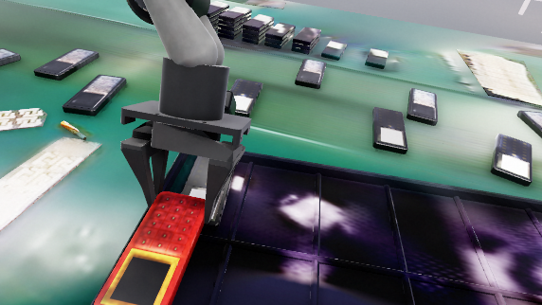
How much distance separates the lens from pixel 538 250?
410 mm

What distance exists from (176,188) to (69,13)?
769 millimetres

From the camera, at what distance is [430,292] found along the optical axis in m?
0.35

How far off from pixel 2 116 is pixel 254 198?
0.41 metres

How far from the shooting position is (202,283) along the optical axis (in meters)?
0.33

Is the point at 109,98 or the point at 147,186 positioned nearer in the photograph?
the point at 147,186

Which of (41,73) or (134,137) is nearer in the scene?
(134,137)

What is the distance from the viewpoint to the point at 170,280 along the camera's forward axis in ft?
0.87

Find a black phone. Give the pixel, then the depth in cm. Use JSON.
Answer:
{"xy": [56, 72], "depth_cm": 62.3}

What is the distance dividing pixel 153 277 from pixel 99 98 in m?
0.40

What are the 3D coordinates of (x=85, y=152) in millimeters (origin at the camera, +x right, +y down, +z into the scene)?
(-254, -1, 470)

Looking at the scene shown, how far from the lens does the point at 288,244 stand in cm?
37.6

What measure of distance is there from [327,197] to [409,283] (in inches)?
5.43

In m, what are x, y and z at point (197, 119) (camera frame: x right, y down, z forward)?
(-0.061, -0.027, 0.284)

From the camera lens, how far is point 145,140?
30.5cm

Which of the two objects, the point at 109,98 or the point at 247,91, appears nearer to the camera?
the point at 109,98

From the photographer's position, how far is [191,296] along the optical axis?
0.32m

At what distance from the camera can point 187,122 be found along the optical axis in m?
0.28
